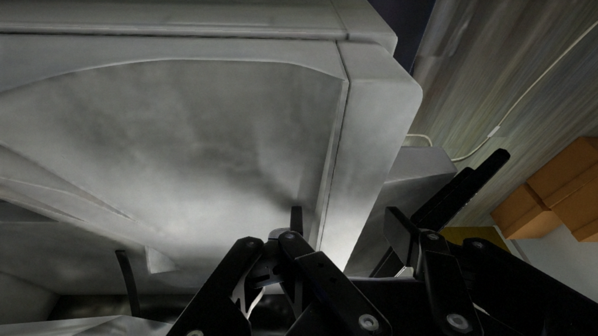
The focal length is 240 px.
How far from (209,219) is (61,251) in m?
0.17

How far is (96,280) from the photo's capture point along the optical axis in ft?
0.96

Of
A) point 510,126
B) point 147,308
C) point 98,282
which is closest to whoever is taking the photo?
point 98,282

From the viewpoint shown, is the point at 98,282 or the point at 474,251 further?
the point at 98,282

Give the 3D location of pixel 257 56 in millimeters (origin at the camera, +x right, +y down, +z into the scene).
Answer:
(-15, -41, 87)

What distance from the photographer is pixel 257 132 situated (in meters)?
0.11

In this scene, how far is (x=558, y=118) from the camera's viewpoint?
1.39 metres

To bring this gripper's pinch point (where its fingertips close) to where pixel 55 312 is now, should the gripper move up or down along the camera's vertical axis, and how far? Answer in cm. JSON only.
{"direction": "down", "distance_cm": 16.2}

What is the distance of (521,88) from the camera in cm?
124.4

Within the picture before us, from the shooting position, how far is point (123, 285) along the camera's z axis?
30.9cm

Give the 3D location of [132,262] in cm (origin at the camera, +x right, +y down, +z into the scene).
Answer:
(-17.7, 10.0, 25.0)

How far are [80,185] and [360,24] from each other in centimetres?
14.3

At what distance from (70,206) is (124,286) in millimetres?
258

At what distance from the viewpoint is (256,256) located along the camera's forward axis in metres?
0.10

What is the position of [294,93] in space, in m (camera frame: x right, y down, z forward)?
(-0.002, -0.030, 0.094)

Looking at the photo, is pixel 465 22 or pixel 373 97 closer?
pixel 373 97

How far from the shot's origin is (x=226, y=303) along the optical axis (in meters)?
0.08

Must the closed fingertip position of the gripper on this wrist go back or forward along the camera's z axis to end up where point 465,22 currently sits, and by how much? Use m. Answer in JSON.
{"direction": "forward", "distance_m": 0.839}

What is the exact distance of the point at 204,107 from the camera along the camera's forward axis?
0.328 feet

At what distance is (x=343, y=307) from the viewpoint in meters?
0.07

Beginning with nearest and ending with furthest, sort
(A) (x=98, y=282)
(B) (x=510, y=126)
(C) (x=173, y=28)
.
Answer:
(C) (x=173, y=28)
(A) (x=98, y=282)
(B) (x=510, y=126)

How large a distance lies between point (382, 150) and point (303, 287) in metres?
0.07

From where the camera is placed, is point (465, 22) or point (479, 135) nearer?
point (465, 22)

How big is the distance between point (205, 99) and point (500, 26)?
1426 mm

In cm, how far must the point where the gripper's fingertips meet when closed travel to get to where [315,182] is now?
4.8

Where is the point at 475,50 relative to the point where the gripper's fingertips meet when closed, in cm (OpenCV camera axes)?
(79.0, -58.1, 92.5)

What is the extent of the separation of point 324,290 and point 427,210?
7.46 inches
